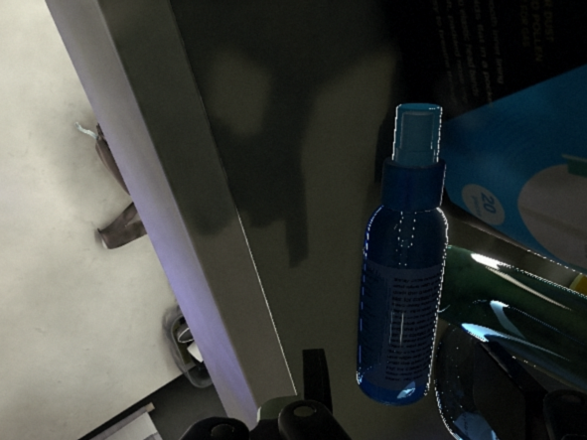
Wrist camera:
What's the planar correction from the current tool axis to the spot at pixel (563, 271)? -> right: 15.0 centimetres; down: 1.2 centimetres
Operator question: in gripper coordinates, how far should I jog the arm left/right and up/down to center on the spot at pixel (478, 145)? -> right: 3.5 centimetres; up: 7.2 centimetres
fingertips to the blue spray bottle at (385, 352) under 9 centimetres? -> yep
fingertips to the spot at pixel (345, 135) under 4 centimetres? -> nope
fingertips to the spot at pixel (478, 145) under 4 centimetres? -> nope
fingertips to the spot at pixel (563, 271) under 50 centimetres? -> yep
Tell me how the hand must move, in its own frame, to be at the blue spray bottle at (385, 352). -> right: 0.4 centimetres; down: 1.1 centimetres; forward: 4.0 centimetres
